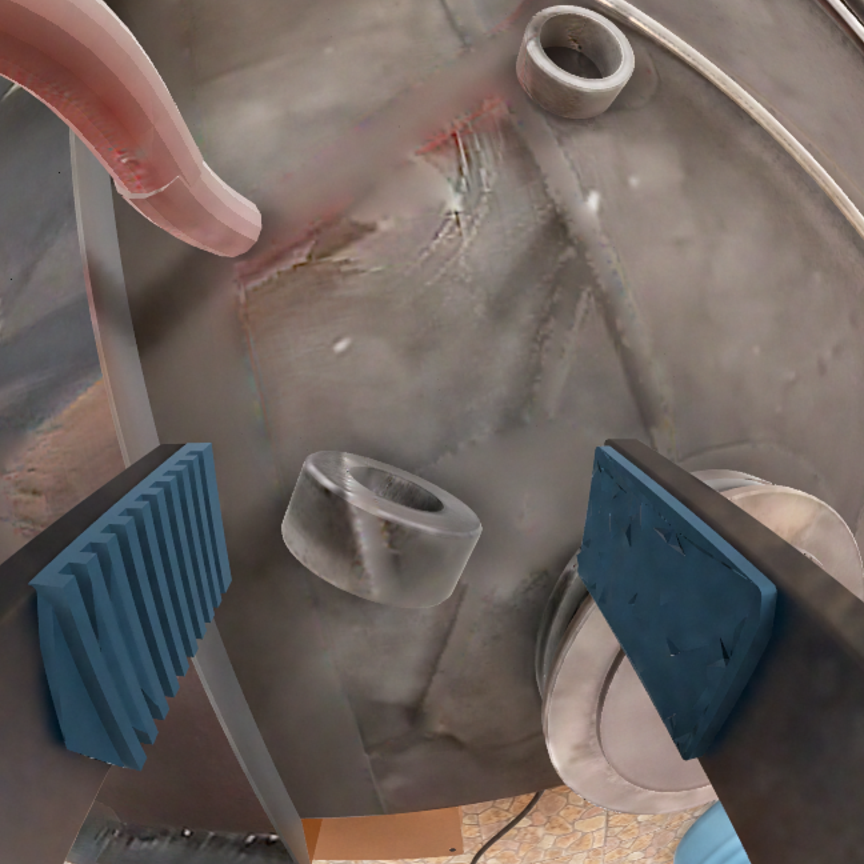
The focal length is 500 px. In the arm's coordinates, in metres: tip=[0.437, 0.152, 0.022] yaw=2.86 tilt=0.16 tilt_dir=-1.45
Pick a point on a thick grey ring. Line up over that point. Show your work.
Thick grey ring: pixel (352, 532)
Spot straight below the gripper: (410, 450)
Error right in the image ≈ -0.010 m
Error up in the image ≈ -0.009 m
Image right, in the arm's axes = (cos(yaw), sin(yaw)) = (cos(2.86), sin(2.86)) = (-0.961, 0.278)
Image up, in the arm's axes = (-sin(yaw), cos(yaw)) = (-0.278, -0.961)
Move = error right × image right + error up × image up = -0.010 × (-0.961, 0.278) + (-0.009) × (-0.278, -0.961) = (0.012, 0.006) m
Target = tip + move = (0.437, 0.152) + (0.012, 0.006) = (0.449, 0.158) m
Length of the move = √(0.012² + 0.006²) = 0.013 m
Lined up already (within 0.02 m)? 0.013 < 0.02, so yes
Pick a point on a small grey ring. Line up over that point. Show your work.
Small grey ring: pixel (560, 20)
Spot straight below the gripper: (410, 450)
Error right in the image ≈ 0.045 m
Error up in the image ≈ 0.121 m
Image right, in the arm's axes = (cos(yaw), sin(yaw)) = (cos(2.86), sin(2.86)) = (-0.961, 0.278)
Image up, in the arm's axes = (-sin(yaw), cos(yaw)) = (-0.278, -0.961)
Move = error right × image right + error up × image up = 0.045 × (-0.961, 0.278) + 0.121 × (-0.278, -0.961) = (-0.077, -0.104) m
Target = tip + move = (0.437, 0.152) + (-0.077, -0.104) = (0.360, 0.048) m
Length of the move = √((-0.077)² + (-0.104)²) = 0.129 m
Lined up already (within 0.02 m)? 0.129 ≥ 0.02, so no
